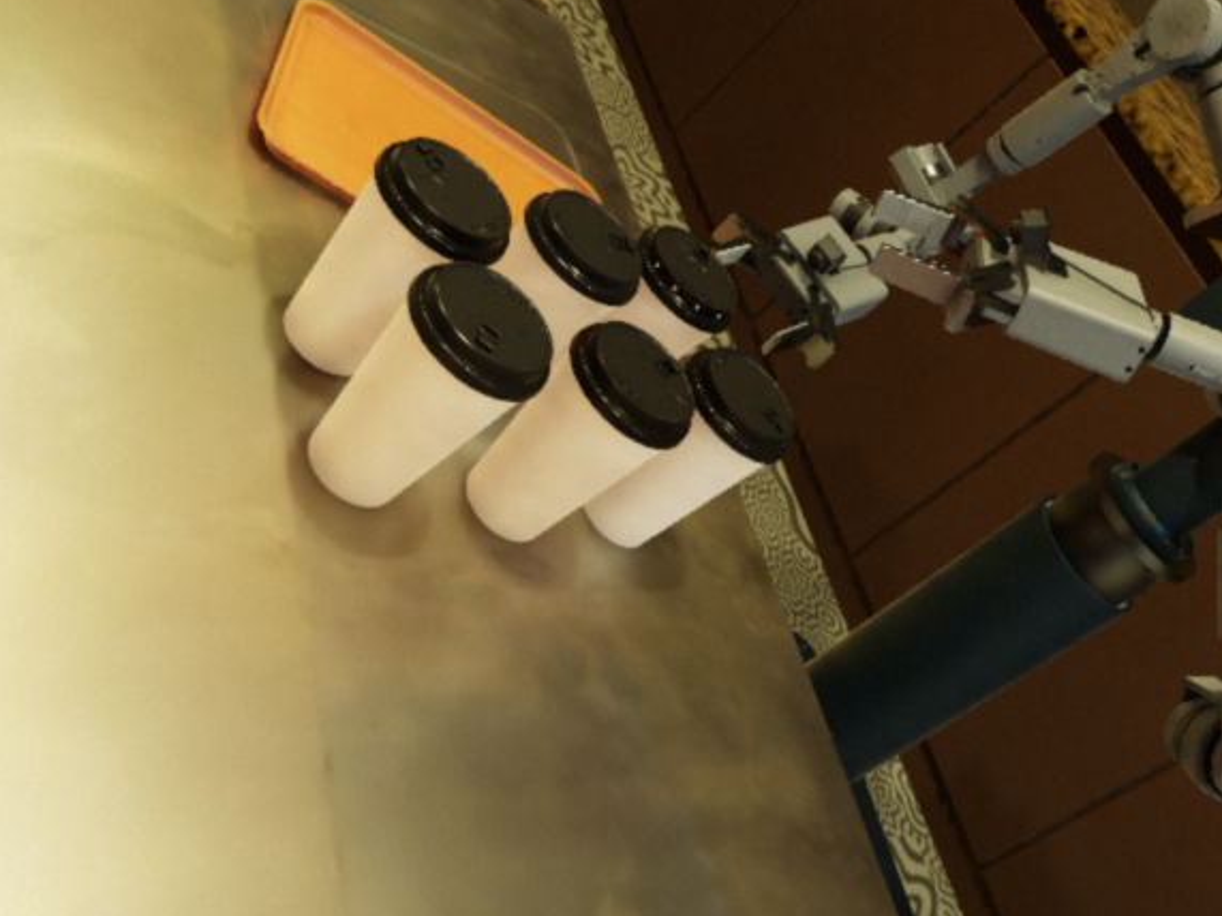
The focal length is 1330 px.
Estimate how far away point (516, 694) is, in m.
0.77
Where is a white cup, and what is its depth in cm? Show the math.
Position in the image: (431, 407)
Edge pixels: (351, 380), (439, 462)
Span in pixels = sqrt((439 - 351)^2 + (462 - 380)^2) = 120 px
Actual span: about 6.7 cm
Depth = focal length * actual span / span in pixels = 1330 * 6.7 / 120 = 74.3 cm
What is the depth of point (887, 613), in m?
1.58
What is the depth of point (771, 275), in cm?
117.3
